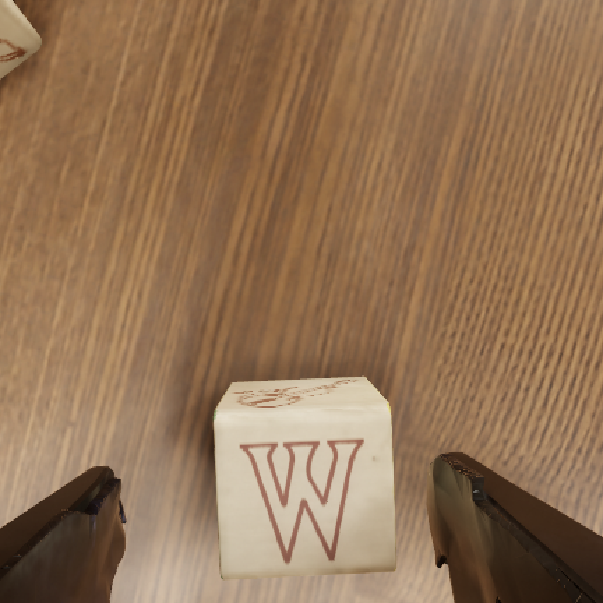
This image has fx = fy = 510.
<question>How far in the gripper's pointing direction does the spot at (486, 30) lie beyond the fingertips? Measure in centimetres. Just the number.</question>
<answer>5.4</answer>
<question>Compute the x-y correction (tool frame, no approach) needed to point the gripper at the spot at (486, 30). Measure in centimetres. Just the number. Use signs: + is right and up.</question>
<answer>[+4.8, +8.0]</answer>
